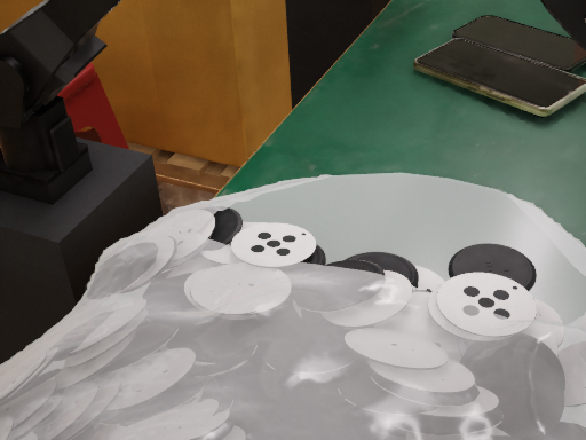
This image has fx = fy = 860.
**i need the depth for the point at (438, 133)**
798 millimetres

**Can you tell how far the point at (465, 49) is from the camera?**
906 millimetres

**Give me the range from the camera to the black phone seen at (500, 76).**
852 millimetres

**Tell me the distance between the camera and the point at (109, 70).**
1902 millimetres

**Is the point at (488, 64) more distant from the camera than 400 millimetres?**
Yes

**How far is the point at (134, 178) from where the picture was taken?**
781 millimetres

